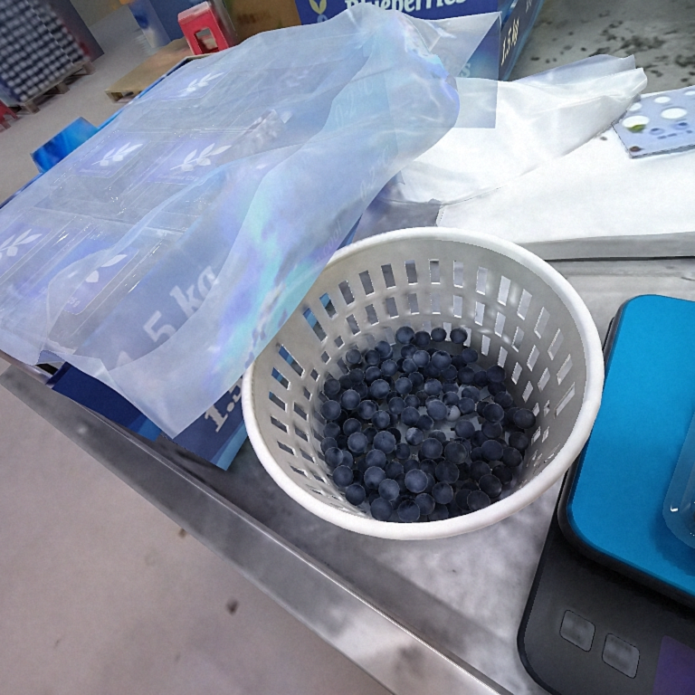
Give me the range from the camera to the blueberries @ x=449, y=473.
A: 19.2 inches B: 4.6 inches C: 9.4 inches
C
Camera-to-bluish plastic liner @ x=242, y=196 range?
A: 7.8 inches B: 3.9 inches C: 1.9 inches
A
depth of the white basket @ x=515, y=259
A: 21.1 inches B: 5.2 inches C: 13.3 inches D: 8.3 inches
D
